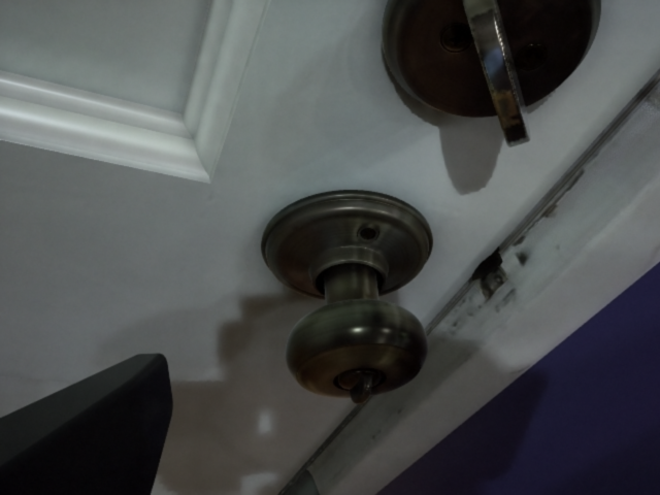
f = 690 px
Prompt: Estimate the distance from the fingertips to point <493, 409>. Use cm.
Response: about 33.1 centimetres

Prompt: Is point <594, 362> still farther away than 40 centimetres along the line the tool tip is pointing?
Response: no

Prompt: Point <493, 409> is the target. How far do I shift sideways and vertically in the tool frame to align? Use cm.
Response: 6.4 centimetres to the right / 17.4 centimetres down

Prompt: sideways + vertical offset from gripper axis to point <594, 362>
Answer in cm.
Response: 11.3 centimetres to the right / 12.6 centimetres down

